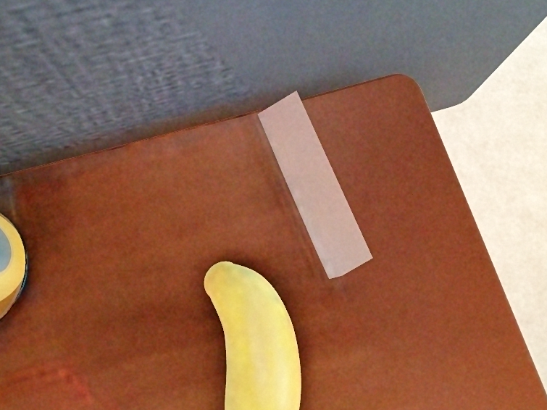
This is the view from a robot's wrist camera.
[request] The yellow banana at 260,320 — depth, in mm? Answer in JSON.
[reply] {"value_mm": 189}
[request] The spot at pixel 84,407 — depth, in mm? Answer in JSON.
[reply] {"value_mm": 202}
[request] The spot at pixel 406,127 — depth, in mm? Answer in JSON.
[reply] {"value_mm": 237}
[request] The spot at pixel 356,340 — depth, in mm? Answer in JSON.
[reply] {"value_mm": 212}
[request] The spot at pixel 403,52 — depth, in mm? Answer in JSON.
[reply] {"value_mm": 248}
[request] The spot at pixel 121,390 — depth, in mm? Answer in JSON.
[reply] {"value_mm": 204}
